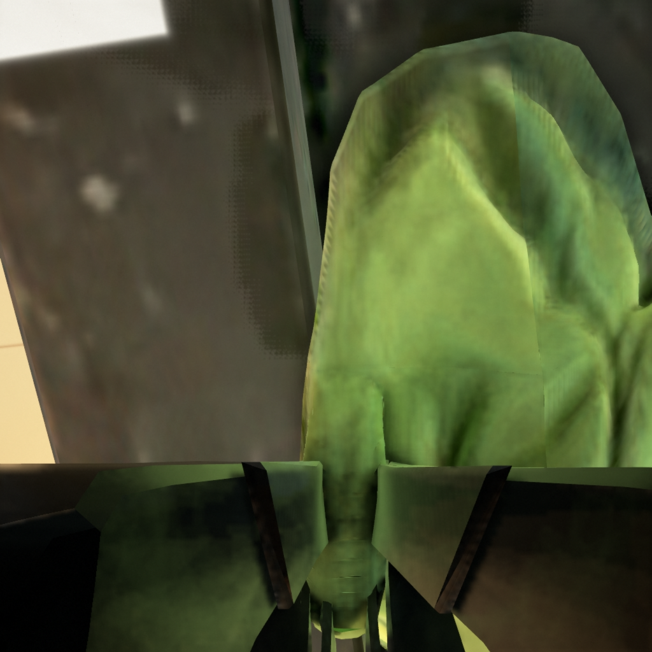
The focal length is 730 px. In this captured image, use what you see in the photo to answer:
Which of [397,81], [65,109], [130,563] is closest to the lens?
[130,563]

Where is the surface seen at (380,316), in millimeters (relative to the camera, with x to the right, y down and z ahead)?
(7, -1, 88)

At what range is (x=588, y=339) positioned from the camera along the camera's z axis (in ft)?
0.282

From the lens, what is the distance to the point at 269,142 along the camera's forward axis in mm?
99

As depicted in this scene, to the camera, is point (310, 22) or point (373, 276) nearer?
point (373, 276)

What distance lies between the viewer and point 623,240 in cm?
9.1

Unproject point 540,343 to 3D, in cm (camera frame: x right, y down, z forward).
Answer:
(2.4, 0.2, 8.1)

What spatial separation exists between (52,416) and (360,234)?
61 mm

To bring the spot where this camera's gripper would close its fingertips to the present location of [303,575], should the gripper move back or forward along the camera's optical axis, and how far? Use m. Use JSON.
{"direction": "back", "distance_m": 0.039}

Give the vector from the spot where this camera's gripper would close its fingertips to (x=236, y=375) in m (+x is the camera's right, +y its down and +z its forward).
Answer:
(-0.016, -0.016, 0.018)

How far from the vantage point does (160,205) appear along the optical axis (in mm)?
103

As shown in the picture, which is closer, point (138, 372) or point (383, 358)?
point (383, 358)

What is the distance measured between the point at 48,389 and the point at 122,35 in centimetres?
5.4

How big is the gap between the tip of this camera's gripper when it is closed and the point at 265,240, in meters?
0.039

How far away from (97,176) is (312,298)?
35 mm

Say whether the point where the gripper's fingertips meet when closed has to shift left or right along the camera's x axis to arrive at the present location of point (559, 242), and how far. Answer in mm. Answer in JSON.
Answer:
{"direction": "right", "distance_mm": 24}

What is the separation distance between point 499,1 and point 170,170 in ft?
0.176

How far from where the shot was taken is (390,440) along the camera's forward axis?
0.292 feet

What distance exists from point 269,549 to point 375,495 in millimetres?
40

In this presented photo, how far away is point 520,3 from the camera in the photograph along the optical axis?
10.6 centimetres

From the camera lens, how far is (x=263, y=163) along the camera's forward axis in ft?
0.328

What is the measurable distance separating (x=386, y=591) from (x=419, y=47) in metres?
0.077

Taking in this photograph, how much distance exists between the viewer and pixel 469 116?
77mm

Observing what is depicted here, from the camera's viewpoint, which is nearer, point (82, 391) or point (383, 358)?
point (383, 358)

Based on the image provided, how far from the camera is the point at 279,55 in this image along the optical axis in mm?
97

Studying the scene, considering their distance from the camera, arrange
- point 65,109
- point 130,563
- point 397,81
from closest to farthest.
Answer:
point 130,563
point 397,81
point 65,109

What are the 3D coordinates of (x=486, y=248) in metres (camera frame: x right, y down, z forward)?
(0.018, -0.008, 0.080)
